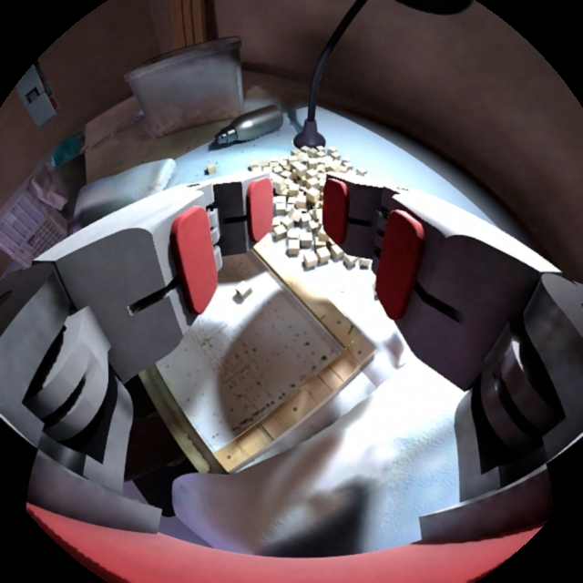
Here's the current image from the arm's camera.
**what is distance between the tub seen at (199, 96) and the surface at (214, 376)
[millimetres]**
They're about 468 millimetres apart.

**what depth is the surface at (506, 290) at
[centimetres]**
I'd say 3.4 centimetres.

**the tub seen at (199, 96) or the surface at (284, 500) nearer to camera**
The surface at (284, 500), I think.

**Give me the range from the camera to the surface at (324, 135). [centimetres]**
Close to 31.7 centimetres.

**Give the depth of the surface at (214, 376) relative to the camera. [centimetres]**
17.8 centimetres or so.

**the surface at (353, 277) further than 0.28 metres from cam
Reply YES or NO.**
NO

